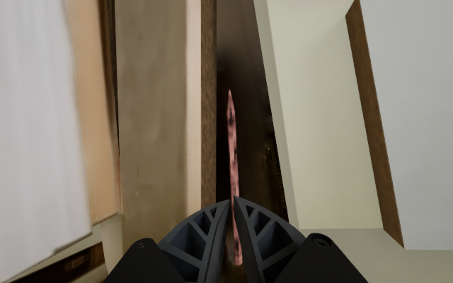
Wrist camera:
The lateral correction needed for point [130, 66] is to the left.
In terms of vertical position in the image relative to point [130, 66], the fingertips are further down.
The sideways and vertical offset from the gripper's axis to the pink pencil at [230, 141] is 0.0 in to the left and 1.6 in up.
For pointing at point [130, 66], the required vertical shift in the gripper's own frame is up.
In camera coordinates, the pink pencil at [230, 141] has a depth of 5.6 in.
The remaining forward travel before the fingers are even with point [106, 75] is 0.6 in.
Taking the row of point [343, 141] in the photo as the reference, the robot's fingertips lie below it.
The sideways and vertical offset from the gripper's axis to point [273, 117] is 1.2 in to the right and 2.4 in up.
